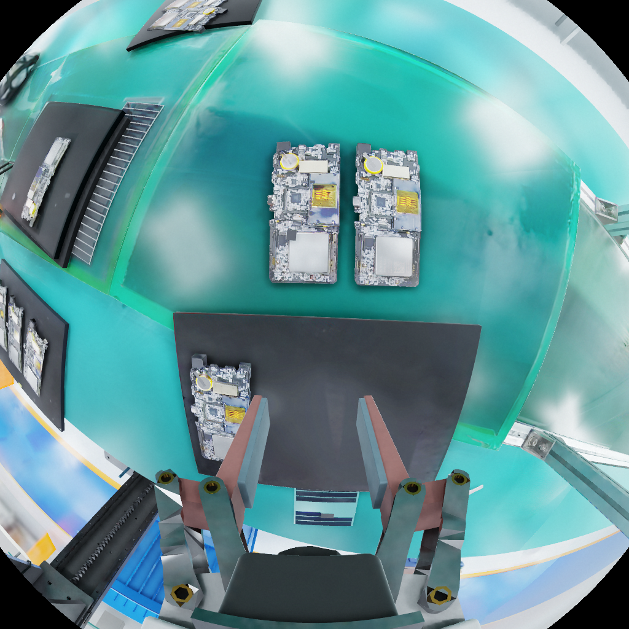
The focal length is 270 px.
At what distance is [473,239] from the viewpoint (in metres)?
0.27

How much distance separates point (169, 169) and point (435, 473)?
1.754 feet

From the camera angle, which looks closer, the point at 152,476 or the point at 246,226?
the point at 246,226

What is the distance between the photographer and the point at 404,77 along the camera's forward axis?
0.25 m

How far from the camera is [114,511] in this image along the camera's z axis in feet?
1.55

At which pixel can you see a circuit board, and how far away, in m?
[299, 172], 0.259 m

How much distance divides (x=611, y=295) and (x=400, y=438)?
0.51 m

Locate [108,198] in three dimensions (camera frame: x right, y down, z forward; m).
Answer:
(-0.287, -0.162, 0.274)

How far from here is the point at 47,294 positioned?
1.035 ft

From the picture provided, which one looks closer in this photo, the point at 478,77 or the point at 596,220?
the point at 478,77

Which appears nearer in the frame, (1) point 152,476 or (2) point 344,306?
(2) point 344,306

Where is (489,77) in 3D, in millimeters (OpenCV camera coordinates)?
(293, -397, 255)

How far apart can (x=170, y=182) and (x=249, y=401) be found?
28.3 cm

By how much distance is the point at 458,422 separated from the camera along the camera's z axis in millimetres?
298

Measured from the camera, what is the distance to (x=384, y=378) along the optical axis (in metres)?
0.28

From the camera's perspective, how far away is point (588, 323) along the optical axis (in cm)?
30.0

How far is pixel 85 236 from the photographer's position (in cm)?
28.1

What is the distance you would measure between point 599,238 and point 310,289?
0.54m
